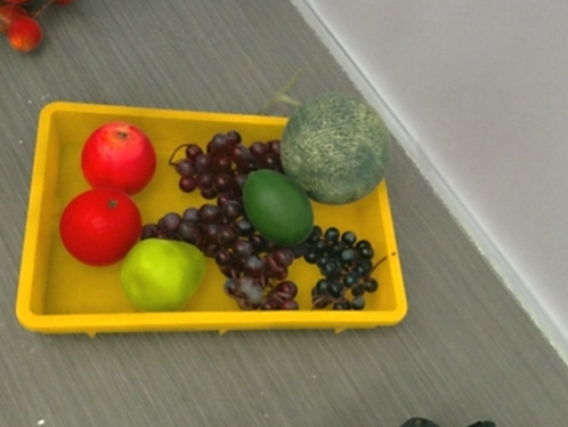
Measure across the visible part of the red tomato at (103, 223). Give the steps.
Actual size ≈ 8.0 cm
Edge pixels: (71, 256), (130, 197)
Apparent size = √((130 − 71)² + (256 − 197)²) = 83 px
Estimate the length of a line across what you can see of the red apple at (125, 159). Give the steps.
Actual size ≈ 7.6 cm
Edge pixels: (82, 149), (156, 166)
Apparent size = √((156 − 82)² + (166 − 149)²) = 76 px
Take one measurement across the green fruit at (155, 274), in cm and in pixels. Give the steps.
Actual size ≈ 7.7 cm
Edge pixels: (122, 265), (198, 287)
Apparent size = √((198 − 122)² + (287 − 265)²) = 79 px
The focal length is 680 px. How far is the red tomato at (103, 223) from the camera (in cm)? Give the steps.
Distance from the camera = focal length × actual size ÷ apparent size = 680 × 8.0 ÷ 83 = 65.5 cm
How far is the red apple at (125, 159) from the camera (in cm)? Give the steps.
Distance from the camera = focal length × actual size ÷ apparent size = 680 × 7.6 ÷ 76 = 68.0 cm
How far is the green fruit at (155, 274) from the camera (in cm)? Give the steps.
Distance from the camera = focal length × actual size ÷ apparent size = 680 × 7.7 ÷ 79 = 66.3 cm
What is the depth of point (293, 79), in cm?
81.0
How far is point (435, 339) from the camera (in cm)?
76.0
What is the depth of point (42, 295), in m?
0.655
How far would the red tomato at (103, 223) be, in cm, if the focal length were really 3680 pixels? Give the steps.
Distance from the camera = focal length × actual size ÷ apparent size = 3680 × 8.0 ÷ 83 = 354.7 cm
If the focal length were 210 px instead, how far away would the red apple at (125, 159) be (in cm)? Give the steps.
Distance from the camera = focal length × actual size ÷ apparent size = 210 × 7.6 ÷ 76 = 21.0 cm
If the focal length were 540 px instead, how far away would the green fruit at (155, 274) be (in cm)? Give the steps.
Distance from the camera = focal length × actual size ÷ apparent size = 540 × 7.7 ÷ 79 = 52.6 cm
